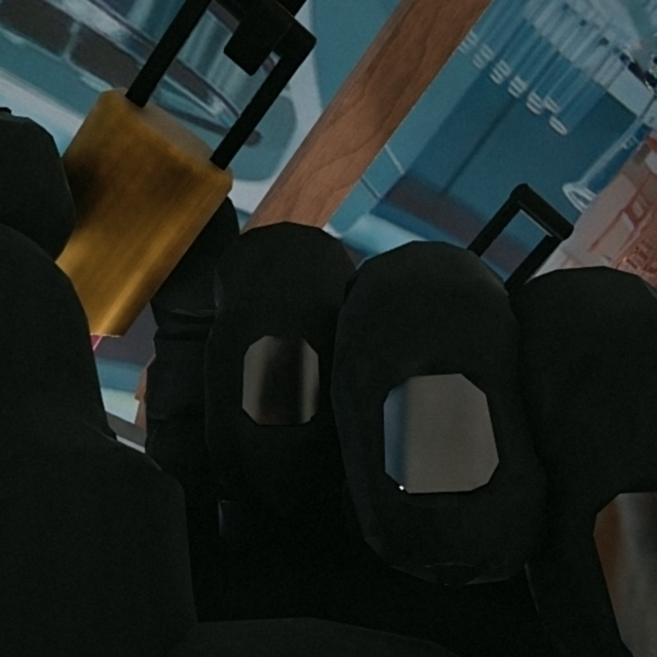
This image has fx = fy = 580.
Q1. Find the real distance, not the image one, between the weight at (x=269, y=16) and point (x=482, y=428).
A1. About 2.8 in.

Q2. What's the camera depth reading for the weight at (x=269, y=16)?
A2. About 3.3 in.

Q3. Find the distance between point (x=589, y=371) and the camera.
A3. About 1.7 in.

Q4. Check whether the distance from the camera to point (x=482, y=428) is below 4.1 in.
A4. Yes.

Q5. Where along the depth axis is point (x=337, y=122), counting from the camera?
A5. About 6.8 in.

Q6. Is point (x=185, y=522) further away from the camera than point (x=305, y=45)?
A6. No.

